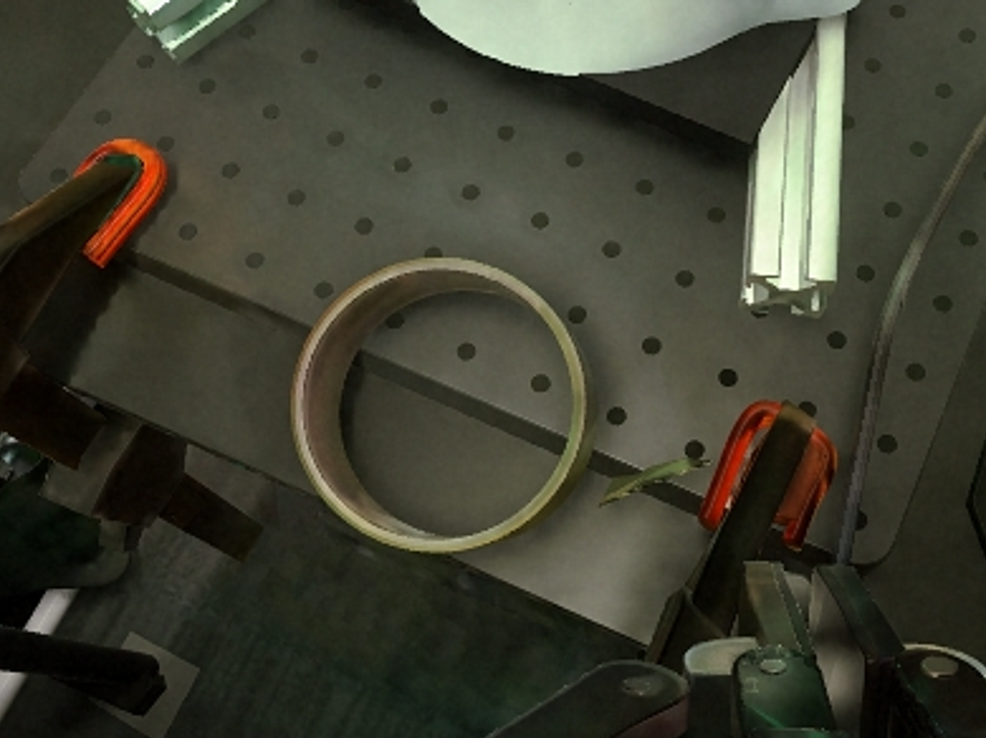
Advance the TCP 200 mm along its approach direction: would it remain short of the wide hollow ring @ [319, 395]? no
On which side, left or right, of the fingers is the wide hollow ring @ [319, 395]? left
